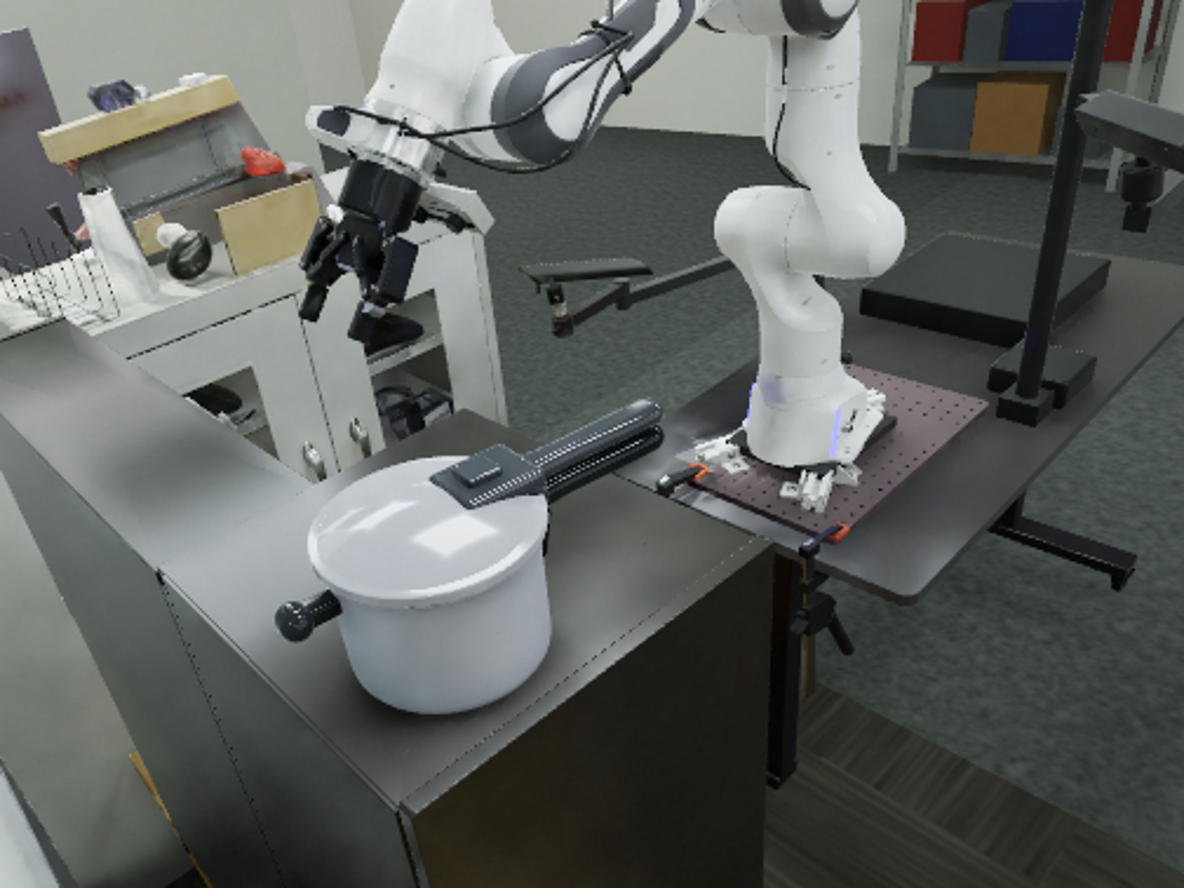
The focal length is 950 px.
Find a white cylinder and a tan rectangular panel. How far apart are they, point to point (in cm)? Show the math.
White cylinder: at (139, 280), depth: about 163.7 cm
Tan rectangular panel: at (268, 238), depth: about 171.6 cm
Difference in the image plane: about 22.5 cm
Depth difference = 171.6 - 163.7 = 7.9 cm
Total distance = sqrt(difference in the image plane^2 + depth difference^2) = sqrt(22.5^2 + 7.9^2) = 23.8 cm
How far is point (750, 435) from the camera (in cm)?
146.8
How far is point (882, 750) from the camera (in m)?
1.95
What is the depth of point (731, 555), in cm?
58.4
